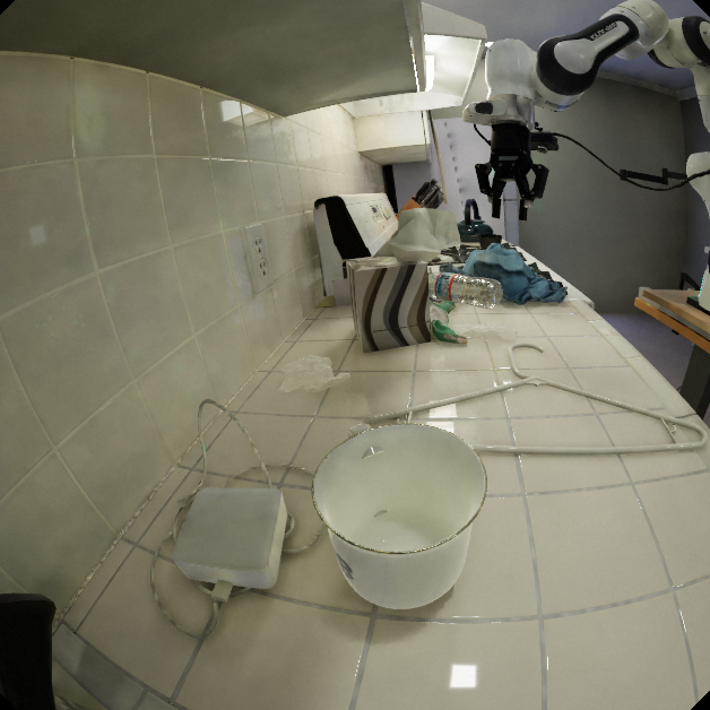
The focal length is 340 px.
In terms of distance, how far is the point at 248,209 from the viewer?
0.488 m

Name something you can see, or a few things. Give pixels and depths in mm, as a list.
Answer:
- striped box (374, 285): 487 mm
- blue cloth (482, 261): 673 mm
- white mug (414, 539): 223 mm
- crumpled white sheet (423, 224): 513 mm
- white power adapter (251, 540): 201 mm
- white hanger (681, 446): 225 mm

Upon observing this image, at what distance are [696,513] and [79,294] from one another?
1.867 ft

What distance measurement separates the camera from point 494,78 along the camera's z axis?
0.406 metres

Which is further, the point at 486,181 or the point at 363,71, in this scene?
the point at 486,181

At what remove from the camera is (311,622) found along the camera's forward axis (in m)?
0.174

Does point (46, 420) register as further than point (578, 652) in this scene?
Yes

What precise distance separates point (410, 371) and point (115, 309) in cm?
37.0

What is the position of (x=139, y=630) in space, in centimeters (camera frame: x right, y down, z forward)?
(-16.0, 20.5, 15.5)

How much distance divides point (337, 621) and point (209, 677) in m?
0.098

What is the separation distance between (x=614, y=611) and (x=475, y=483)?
154 mm

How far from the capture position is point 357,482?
8.03 inches

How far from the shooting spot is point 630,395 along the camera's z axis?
32.6cm

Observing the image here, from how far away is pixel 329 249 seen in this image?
71.8cm

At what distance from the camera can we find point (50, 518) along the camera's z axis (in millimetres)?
169

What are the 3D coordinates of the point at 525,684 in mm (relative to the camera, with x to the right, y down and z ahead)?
(99, 191, 110)

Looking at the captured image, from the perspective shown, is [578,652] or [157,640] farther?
[157,640]

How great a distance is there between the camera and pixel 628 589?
0.139m
